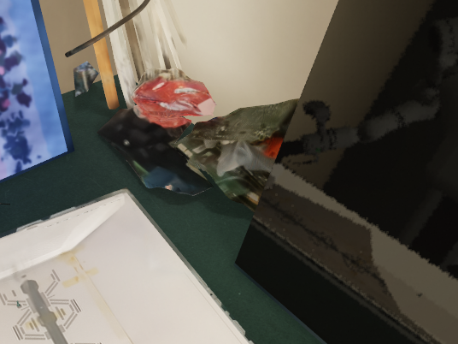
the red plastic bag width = 96 mm
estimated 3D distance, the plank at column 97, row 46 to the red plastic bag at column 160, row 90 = 149 mm
